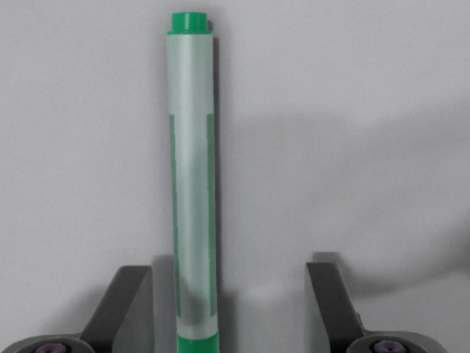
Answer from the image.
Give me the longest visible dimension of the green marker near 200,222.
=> ~0.075 m
